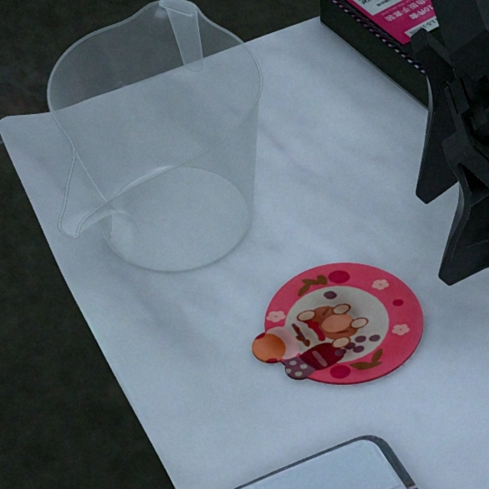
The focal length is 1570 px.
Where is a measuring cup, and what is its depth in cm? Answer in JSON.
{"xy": [131, 154], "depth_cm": 120.7}
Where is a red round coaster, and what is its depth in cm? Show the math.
Location: (326, 323)
Edge pixels: (265, 313), (422, 334)
Size in pixels = sqrt((422 - 265)**2 + (334 - 313)**2) = 158 px
True size ~ 11.3 cm
Depth = focal length * true size / size in pixels = 1570 * 11.3 / 158 = 112.3 cm
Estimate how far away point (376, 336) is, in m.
1.111
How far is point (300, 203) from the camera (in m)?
1.199
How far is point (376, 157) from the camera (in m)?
1.229
